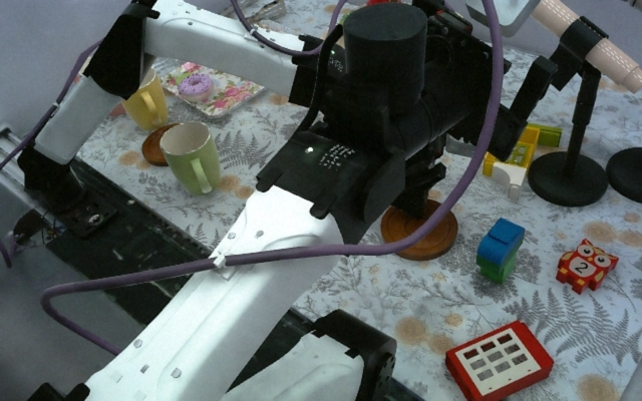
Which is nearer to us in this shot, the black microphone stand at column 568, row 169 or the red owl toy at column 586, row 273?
red owl toy
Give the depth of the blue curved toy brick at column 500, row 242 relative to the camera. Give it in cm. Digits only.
68.1
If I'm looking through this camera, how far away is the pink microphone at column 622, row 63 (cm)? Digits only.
65.7
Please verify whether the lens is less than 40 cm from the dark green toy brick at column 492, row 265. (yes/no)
no
